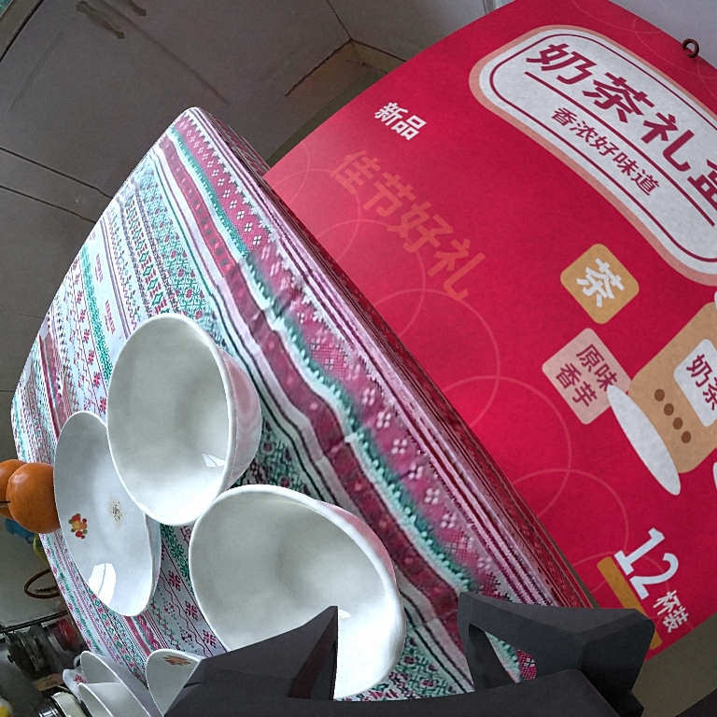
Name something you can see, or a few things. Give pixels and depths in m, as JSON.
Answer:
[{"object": "white bowl", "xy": [160, 413], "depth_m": 0.210}, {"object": "orange fruit", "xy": [37, 477], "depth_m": 0.257}]

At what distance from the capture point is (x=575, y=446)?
0.152 meters

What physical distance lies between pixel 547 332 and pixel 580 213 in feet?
0.221

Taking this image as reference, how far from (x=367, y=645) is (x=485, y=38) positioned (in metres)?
0.370

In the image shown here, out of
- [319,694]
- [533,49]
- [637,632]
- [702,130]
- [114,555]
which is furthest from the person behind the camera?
[114,555]

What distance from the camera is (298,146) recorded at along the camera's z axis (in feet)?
0.742

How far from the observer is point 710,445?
0.397 feet

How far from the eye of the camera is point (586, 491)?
0.147m

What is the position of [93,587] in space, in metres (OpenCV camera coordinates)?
(-0.244, 0.211, 0.230)

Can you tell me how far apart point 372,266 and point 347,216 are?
3.7 centimetres

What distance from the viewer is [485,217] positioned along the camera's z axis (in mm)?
176

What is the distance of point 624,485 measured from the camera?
0.458ft

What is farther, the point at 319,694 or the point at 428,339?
the point at 428,339

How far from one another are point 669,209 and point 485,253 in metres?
0.112

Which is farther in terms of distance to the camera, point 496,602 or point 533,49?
point 533,49

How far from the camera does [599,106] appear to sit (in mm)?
150

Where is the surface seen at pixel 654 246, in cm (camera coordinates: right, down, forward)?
(15.2, -5.8, 14.0)

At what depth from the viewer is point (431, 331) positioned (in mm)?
183
